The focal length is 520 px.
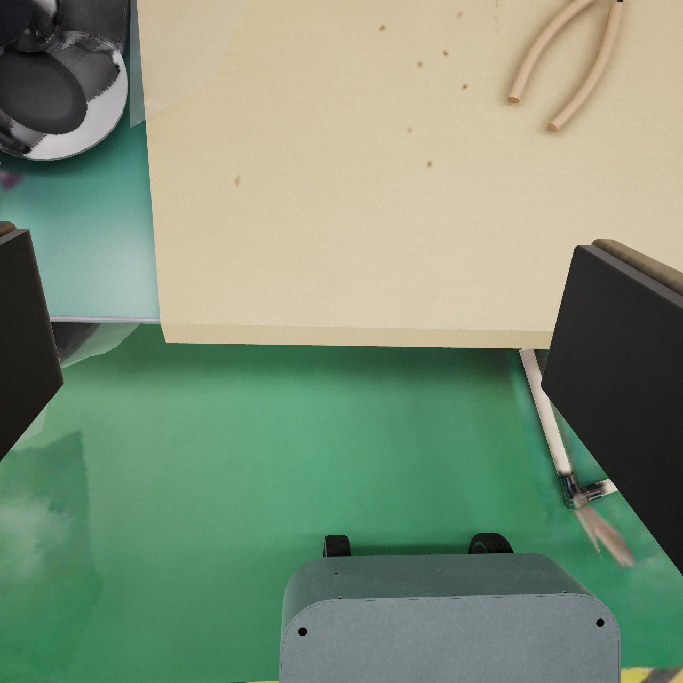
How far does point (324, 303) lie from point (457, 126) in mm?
129

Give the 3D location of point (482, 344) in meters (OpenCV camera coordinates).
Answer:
(0.087, 0.002, 0.322)

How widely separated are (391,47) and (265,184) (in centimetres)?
10.7

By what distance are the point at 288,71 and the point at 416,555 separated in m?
0.791

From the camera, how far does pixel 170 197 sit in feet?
0.964

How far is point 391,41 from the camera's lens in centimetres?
29.9

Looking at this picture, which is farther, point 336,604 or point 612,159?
point 336,604

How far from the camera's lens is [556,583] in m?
0.785

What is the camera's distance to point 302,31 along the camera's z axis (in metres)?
0.296

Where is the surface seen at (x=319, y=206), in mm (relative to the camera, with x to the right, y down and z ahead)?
(-12, -78, 300)

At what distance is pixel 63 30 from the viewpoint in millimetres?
280

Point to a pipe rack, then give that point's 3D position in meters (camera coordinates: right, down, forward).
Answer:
(584, 494), at (0.507, 0.320, 1.090)

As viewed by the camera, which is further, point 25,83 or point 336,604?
point 336,604

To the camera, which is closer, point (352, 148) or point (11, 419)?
point (11, 419)

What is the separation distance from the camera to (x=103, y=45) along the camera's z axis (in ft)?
0.899

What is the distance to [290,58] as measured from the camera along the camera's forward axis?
29.6 cm

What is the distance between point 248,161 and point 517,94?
15.7 centimetres

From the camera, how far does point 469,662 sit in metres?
0.745

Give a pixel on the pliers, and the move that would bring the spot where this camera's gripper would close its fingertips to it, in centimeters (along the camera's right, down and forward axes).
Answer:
(582, 95), offset (14.3, -13.6, 20.7)
